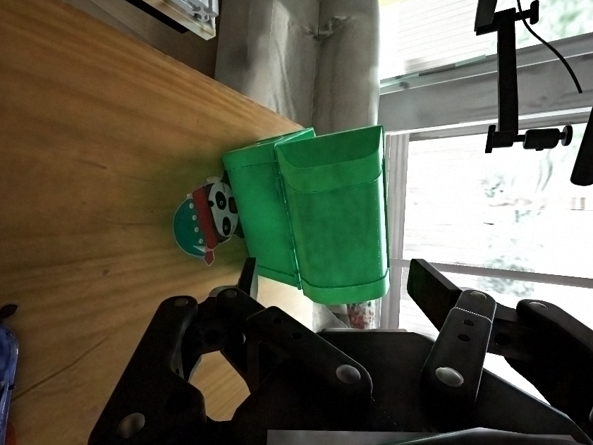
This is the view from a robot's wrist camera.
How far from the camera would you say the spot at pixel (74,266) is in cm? Approx. 14.7 cm
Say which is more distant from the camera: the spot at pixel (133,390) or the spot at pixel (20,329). The spot at pixel (20,329)
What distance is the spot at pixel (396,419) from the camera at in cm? Approx. 6.5 cm
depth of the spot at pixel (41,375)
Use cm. Approx. 13.6 cm
